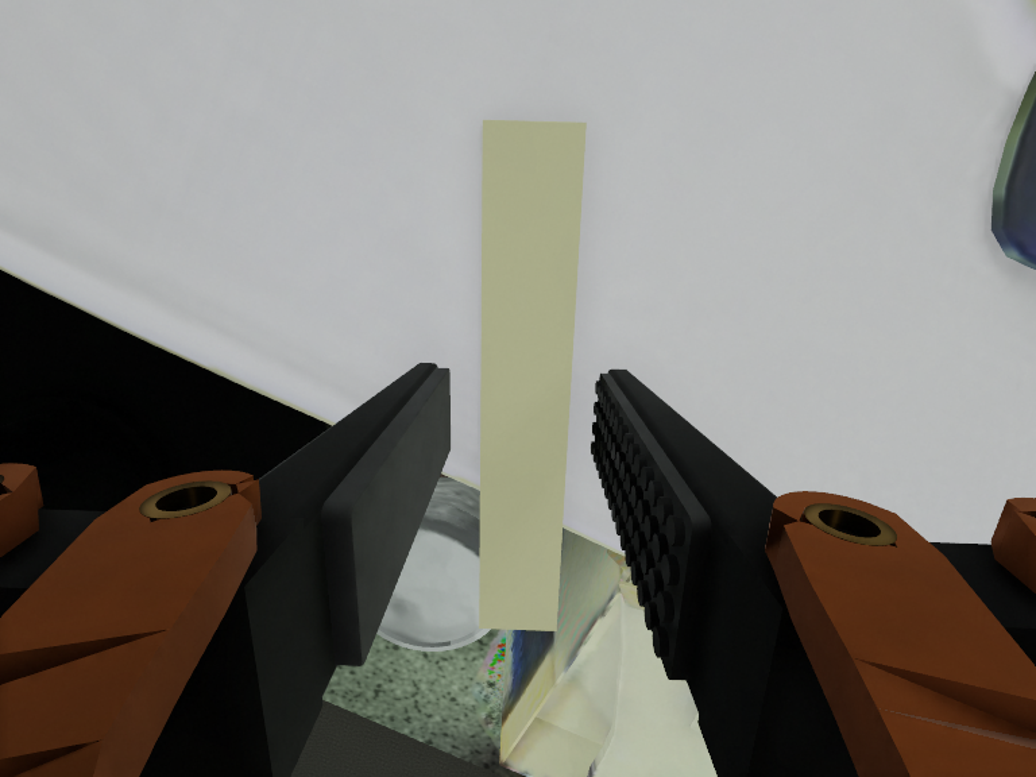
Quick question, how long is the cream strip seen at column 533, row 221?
In real life, the cream strip seen at column 533, row 221 is about 5.7 inches long.
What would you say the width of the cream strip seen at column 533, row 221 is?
The breadth of the cream strip seen at column 533, row 221 is about 1.0 inches.
